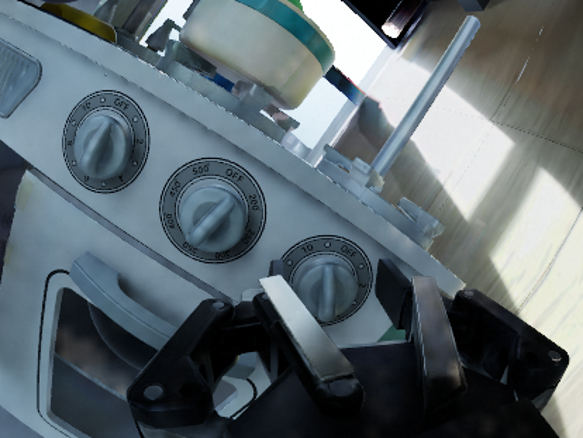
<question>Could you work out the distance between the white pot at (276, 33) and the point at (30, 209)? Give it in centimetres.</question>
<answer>~19.8cm</answer>
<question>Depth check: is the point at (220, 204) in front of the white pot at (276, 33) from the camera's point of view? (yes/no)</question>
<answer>yes</answer>
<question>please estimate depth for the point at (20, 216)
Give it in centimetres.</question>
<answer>~15.5cm</answer>
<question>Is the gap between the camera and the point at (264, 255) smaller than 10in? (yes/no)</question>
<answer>yes</answer>
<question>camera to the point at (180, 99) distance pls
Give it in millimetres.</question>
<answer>~145mm</answer>
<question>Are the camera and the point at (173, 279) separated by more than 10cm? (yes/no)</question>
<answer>yes</answer>
